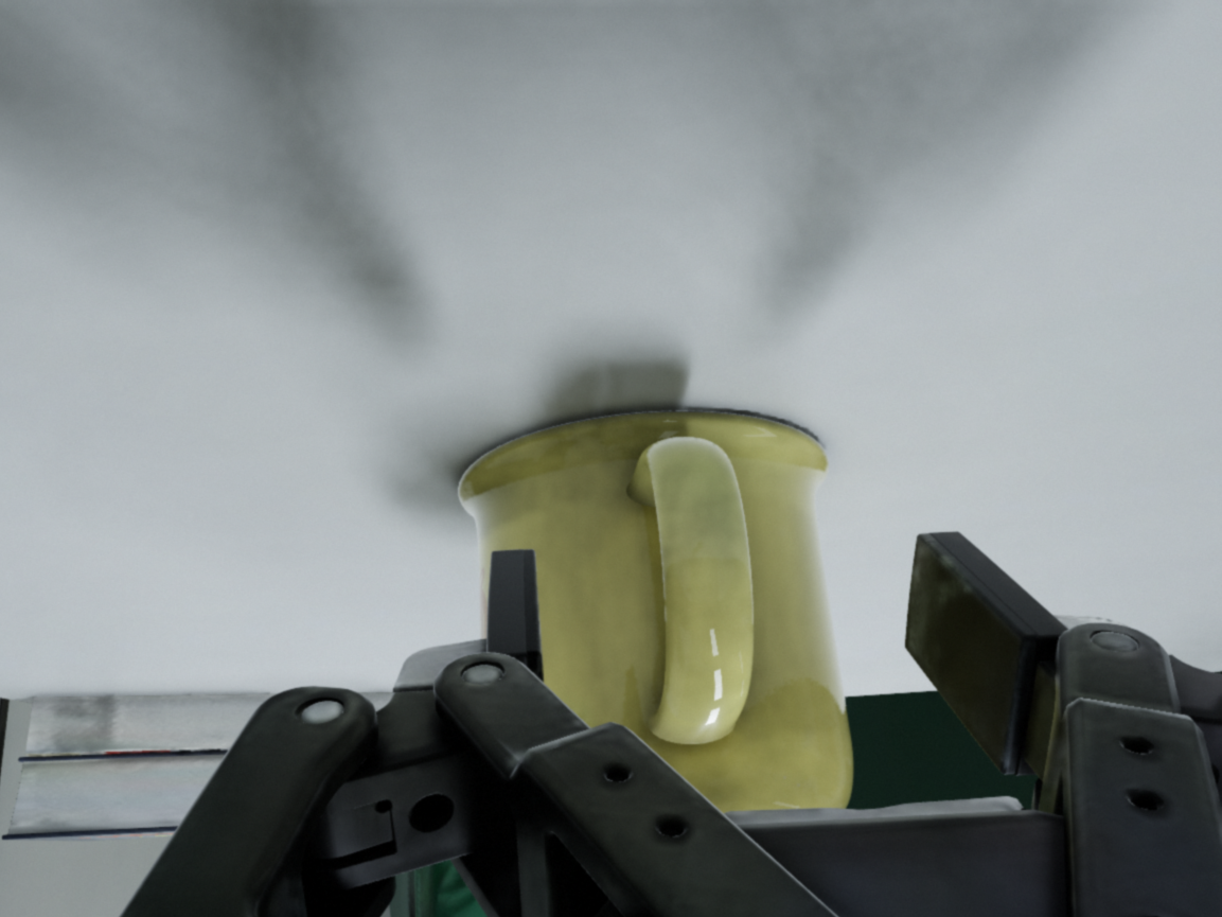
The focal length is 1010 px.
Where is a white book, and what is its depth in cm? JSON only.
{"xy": [198, 712], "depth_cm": 59.0}
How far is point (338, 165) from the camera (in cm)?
13.9
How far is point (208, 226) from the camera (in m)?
0.150
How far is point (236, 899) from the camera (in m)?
0.087
